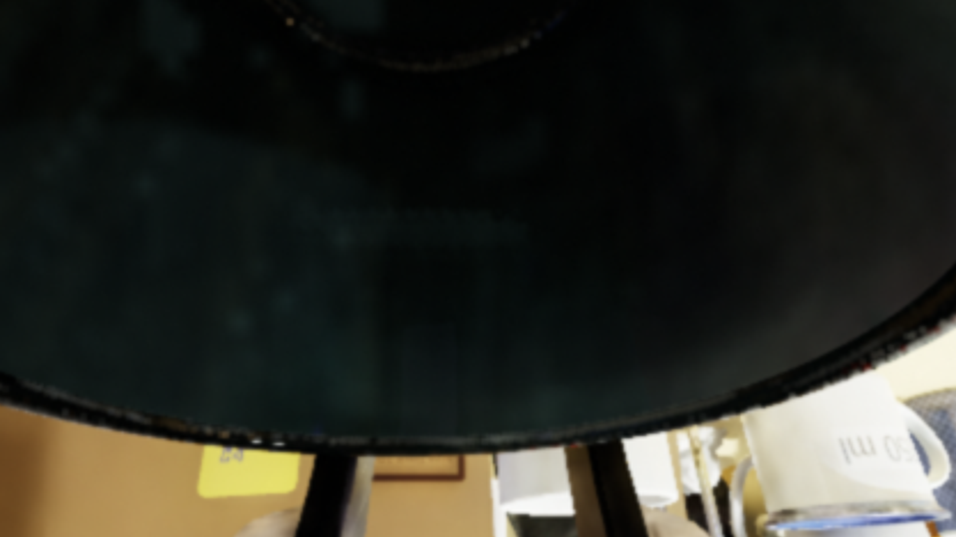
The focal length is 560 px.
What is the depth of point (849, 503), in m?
0.316
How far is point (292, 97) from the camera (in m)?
0.117
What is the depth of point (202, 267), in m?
0.089
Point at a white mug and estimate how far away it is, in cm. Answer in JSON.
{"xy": [831, 460], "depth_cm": 32.8}
